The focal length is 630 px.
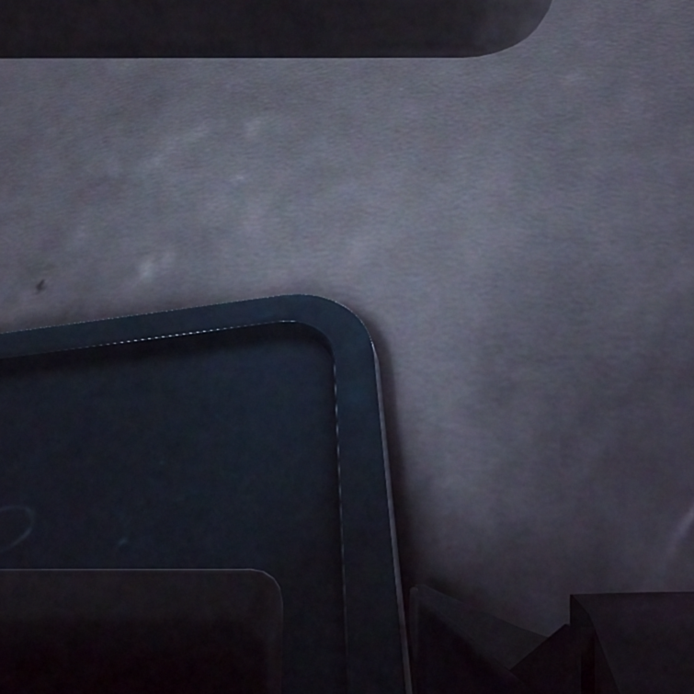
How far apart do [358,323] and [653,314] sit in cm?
8.2

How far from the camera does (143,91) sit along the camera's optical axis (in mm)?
296

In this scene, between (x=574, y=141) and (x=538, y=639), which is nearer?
(x=538, y=639)

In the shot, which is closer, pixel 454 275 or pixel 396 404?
pixel 396 404

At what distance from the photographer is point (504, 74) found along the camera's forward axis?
0.857 feet

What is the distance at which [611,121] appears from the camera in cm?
23.1

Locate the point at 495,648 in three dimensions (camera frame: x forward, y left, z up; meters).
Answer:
(0.084, -0.020, -0.041)

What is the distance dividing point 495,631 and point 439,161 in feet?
0.581

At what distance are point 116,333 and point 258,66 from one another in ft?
0.560

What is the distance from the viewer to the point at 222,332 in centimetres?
18.1

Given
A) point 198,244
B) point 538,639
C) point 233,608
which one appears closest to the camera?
point 233,608

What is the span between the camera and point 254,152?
25.2 centimetres

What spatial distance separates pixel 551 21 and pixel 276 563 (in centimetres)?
26.5

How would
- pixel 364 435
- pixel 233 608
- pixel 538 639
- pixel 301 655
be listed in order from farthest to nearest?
1. pixel 364 435
2. pixel 301 655
3. pixel 538 639
4. pixel 233 608

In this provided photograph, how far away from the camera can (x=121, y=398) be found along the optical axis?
17.6 centimetres

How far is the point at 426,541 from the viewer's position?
0.143m

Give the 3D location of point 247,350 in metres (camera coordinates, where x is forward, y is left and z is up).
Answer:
(0.180, 0.029, -0.001)

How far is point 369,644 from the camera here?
0.122 meters

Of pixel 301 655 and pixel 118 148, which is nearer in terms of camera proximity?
pixel 301 655

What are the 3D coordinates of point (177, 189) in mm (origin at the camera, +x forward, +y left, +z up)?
(243, 65, 61)

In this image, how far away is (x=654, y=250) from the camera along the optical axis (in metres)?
0.189

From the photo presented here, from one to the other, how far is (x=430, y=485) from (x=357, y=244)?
0.297ft

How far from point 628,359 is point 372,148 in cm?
12.8
